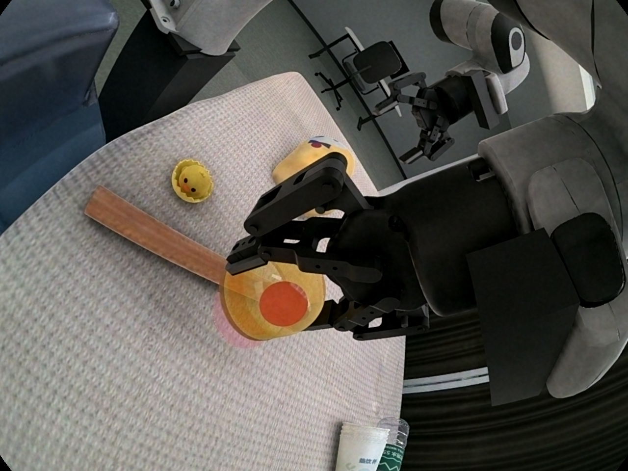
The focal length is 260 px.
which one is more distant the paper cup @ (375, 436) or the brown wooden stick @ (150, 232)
paper cup

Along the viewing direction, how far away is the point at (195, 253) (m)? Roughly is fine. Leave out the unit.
0.21

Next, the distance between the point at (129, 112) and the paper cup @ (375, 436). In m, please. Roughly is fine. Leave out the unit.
0.67

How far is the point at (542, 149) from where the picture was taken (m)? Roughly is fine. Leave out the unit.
0.07

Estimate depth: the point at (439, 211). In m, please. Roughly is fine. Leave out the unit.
0.10

